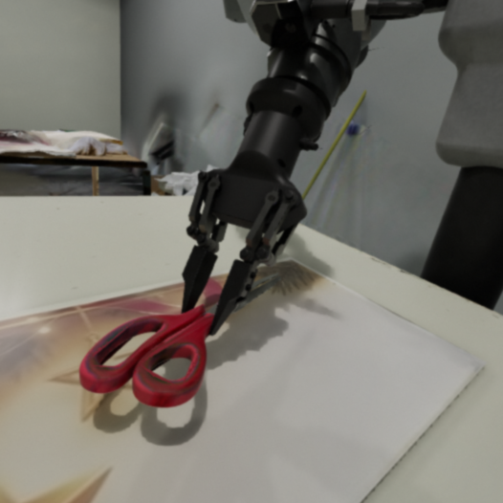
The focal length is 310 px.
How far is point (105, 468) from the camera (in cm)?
17.8
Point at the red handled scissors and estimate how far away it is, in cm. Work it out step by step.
Location: (171, 336)
Endpoints: (101, 338), (206, 358)
Apparent span = √((206 − 101)² + (358 − 338)²) = 107 px
Real span ≈ 6.9 cm
Depth = focal length × real span / apparent span = 310 × 6.9 / 107 = 20.0 cm
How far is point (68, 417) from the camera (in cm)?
20.3
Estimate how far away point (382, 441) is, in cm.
21.9
